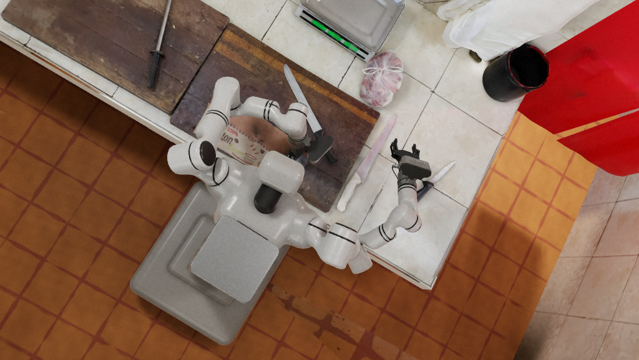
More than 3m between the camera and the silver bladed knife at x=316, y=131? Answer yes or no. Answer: No
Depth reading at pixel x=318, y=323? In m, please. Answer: 3.03m
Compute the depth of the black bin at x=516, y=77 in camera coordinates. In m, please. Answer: 2.42m
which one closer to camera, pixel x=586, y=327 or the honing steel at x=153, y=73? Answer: The honing steel at x=153, y=73
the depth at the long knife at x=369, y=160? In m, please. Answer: 2.24m
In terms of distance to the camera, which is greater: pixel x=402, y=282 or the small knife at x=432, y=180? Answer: Pixel x=402, y=282
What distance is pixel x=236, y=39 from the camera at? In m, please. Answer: 2.17m
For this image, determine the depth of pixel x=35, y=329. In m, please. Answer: 2.77m
